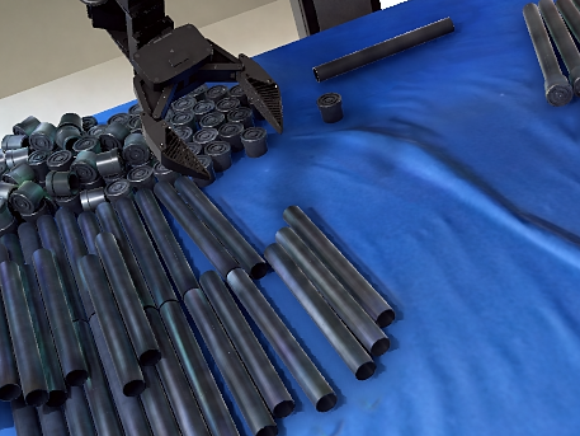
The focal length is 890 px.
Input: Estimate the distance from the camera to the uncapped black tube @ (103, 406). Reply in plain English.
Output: It's about 90.8 cm away.
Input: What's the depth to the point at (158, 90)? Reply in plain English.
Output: It's roughly 96.4 cm from the lens.
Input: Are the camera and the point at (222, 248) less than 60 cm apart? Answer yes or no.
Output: no
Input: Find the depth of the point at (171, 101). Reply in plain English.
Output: Somewhere near 98.6 cm.
